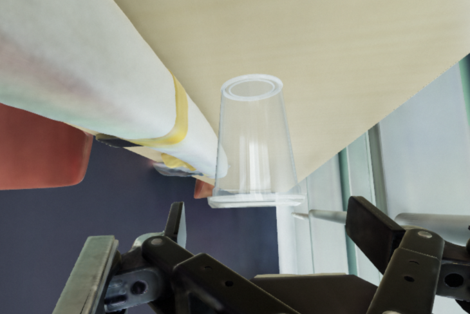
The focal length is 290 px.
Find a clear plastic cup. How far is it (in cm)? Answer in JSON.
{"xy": [246, 109], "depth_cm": 27.3}
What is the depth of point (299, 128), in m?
0.480
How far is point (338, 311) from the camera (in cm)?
7.9
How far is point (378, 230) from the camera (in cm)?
12.7
